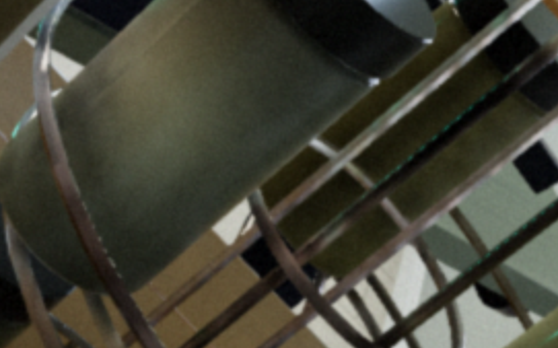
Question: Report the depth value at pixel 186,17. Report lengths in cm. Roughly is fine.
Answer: Estimated at 25 cm.

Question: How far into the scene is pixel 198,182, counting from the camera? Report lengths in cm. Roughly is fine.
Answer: Estimated at 26 cm.

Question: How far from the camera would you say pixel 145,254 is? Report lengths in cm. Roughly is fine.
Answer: That's 27 cm.

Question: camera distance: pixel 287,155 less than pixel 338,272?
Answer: yes

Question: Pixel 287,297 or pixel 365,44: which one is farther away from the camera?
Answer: Pixel 287,297.

